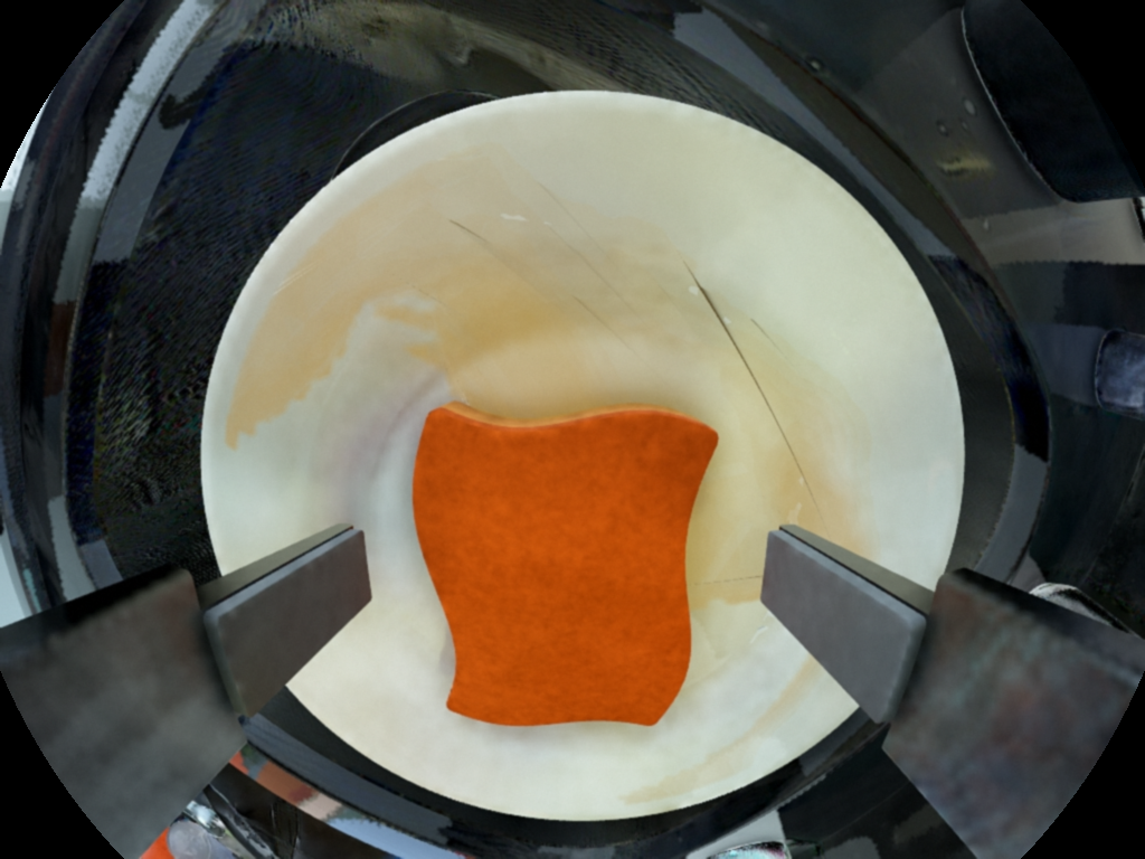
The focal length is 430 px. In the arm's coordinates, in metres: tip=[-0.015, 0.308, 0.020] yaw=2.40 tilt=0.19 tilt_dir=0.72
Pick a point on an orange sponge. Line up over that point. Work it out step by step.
Orange sponge: at (595, 556)
Going straight down, the gripper lands at: (567, 534)
Gap right in the image ≈ 0.007 m
Gap up in the image ≈ -0.006 m
Image right, in the arm's axes = (cos(yaw), sin(yaw)) = (cos(2.40), sin(2.40)) = (-0.737, 0.675)
Image up, in the arm's axes = (-sin(yaw), cos(yaw)) = (-0.675, -0.737)
Move = gap right × image right + gap up × image up = 0.007 × (-0.737, 0.675) + (-0.006) × (-0.675, -0.737) = (-0.001, 0.009) m
Goal = tip + move = (-0.015, 0.308) + (-0.001, 0.009) = (-0.016, 0.317) m
Distance to move = √((-0.001)² + 0.009²) = 0.009 m
Lined up already (within 0.02 m)? 0.009 < 0.02, so yes
